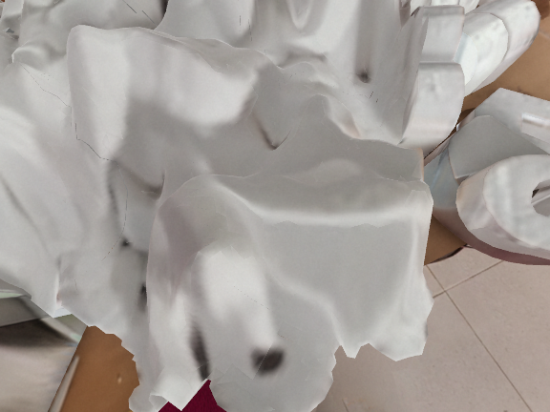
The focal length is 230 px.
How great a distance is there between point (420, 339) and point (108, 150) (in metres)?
0.135

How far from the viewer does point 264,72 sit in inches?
3.29

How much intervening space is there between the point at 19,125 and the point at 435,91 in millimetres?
144

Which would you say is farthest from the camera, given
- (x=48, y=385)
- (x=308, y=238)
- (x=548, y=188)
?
(x=48, y=385)

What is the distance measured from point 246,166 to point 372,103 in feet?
0.203

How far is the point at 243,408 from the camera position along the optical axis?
2.16 inches

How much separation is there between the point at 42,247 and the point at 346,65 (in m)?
0.155

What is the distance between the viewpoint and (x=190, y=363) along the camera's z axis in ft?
0.208

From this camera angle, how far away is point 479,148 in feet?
0.304

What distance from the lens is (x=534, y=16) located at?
0.099 metres

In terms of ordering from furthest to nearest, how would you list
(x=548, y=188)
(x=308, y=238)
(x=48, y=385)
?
1. (x=48, y=385)
2. (x=548, y=188)
3. (x=308, y=238)

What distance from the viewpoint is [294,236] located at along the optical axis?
0.061m

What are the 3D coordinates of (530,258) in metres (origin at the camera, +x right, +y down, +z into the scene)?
(0.098, 0.021, 0.093)

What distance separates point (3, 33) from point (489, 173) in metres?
0.202

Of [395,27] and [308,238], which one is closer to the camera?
[308,238]

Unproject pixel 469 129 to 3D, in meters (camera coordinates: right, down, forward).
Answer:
(0.077, -0.031, 0.095)

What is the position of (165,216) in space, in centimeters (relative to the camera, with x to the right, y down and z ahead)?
(-3.1, 0.3, 6.3)

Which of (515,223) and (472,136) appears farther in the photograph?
(472,136)

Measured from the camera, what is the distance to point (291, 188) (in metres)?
0.067

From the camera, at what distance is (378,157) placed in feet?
0.257

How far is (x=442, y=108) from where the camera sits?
0.272 feet

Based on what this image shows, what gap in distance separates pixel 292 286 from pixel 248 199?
0.026 metres
